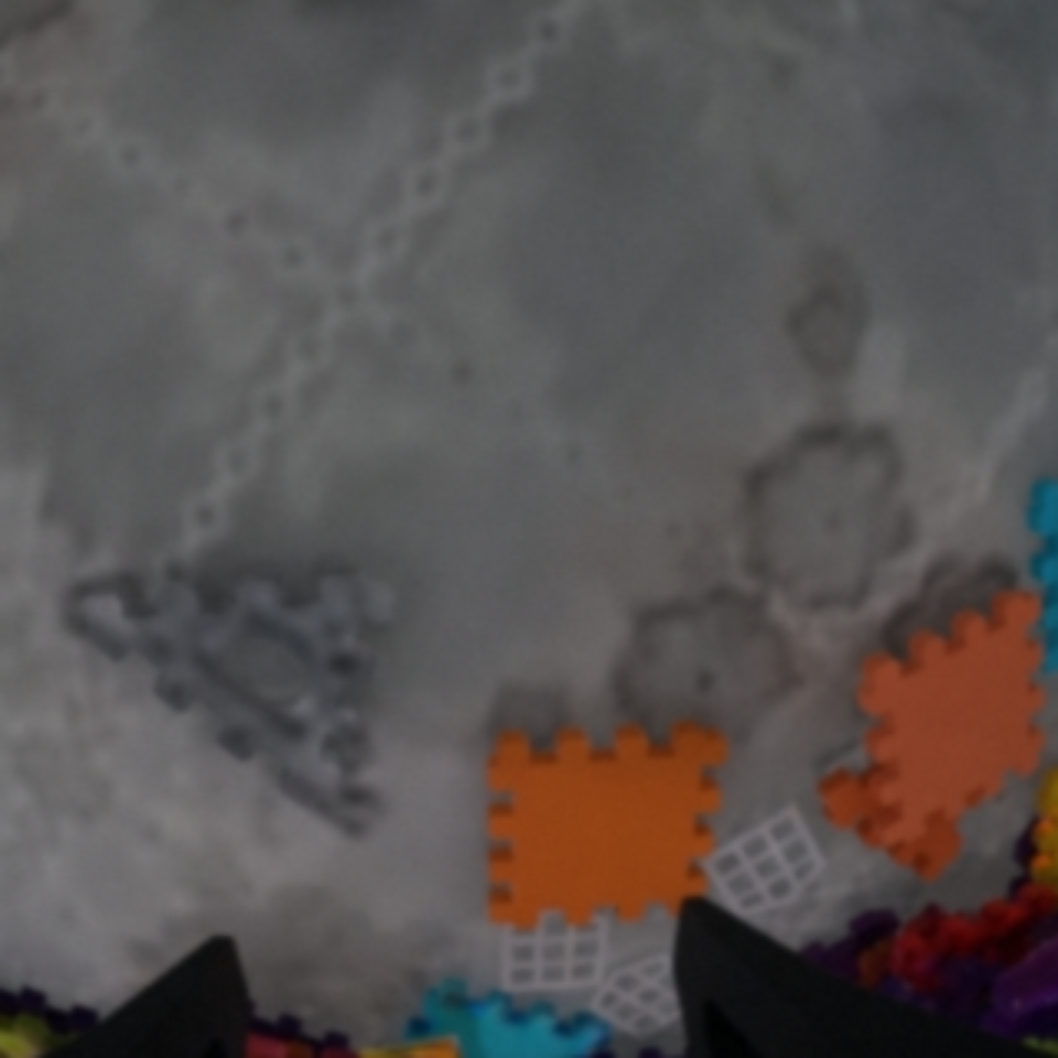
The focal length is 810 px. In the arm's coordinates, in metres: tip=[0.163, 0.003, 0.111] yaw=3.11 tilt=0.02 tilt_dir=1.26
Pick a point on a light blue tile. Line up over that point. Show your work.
Light blue tile: pixel (530, 1043)
Spot straight below the gripper: (450, 757)
Gap right in the image ≈ 0.016 m
Gap up in the image ≈ -0.082 m
Image right, in the arm's axes = (cos(yaw), sin(yaw)) = (cos(3.11), sin(3.11)) = (-1.000, 0.032)
Image up, in the arm's axes = (-sin(yaw), cos(yaw)) = (-0.032, -1.000)
Move = gap right × image right + gap up × image up = 0.016 × (-1.000, 0.032) + (-0.082) × (-0.032, -1.000) = (-0.013, 0.083) m
Target = tip + move = (0.163, 0.003) + (-0.013, 0.083) = (0.150, 0.086) m
Distance to move = √((-0.013)² + 0.083²) = 0.084 m
Lined up before moving (within 0.02 m)? 0.084 ≥ 0.02, so no
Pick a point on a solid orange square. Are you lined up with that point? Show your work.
Solid orange square: pixel (643, 834)
Spot straight below the gripper: (450, 757)
Gap right in the image ≈ 0.038 m
Gap up in the image ≈ -0.016 m
Image right, in the arm's axes = (cos(yaw), sin(yaw)) = (cos(3.11), sin(3.11)) = (-1.000, 0.032)
Image up, in the arm's axes = (-sin(yaw), cos(yaw)) = (-0.032, -1.000)
Move = gap right × image right + gap up × image up = 0.038 × (-1.000, 0.032) + (-0.016) × (-0.032, -1.000) = (-0.037, 0.017) m
Target = tip + move = (0.163, 0.003) + (-0.037, 0.017) = (0.126, 0.020) m
Distance to move = √((-0.037)² + 0.017²) = 0.041 m
Lined up (within 0.02 m)? 0.041 ≥ 0.02, so no
